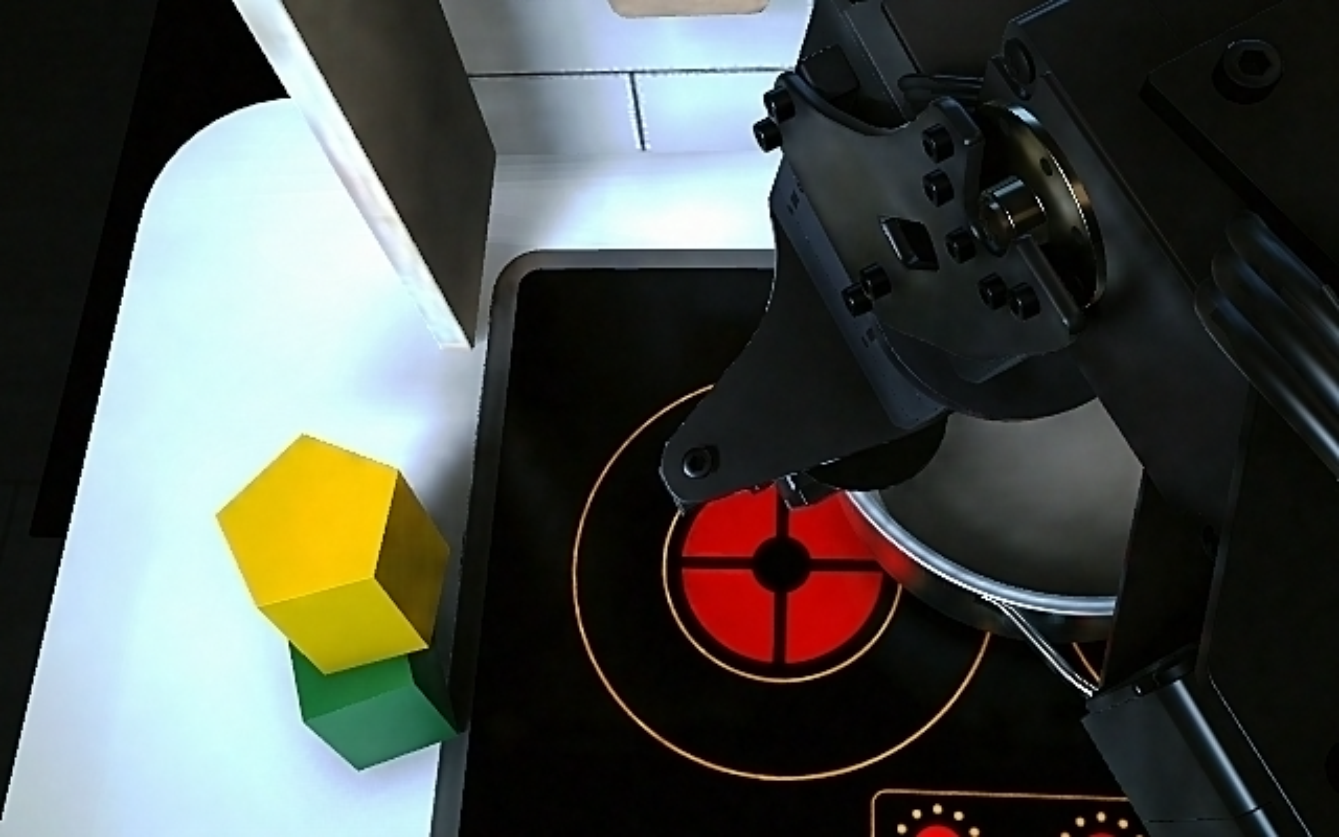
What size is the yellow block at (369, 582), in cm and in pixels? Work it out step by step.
Actual size ≈ 5.3 cm
Edge pixels: (263, 469), (428, 645)
Apparent size = √((428 − 263)² + (645 − 469)²) = 241 px
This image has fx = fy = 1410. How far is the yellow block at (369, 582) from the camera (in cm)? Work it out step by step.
Depth = focal length × actual size / apparent size = 1410 × 5.3 / 241 = 31.0 cm
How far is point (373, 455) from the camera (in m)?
0.386
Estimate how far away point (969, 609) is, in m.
0.325
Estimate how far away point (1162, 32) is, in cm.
11.0
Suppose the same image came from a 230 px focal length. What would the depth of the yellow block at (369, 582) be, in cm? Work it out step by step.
Depth = focal length × actual size / apparent size = 230 × 5.3 / 241 = 5.1 cm
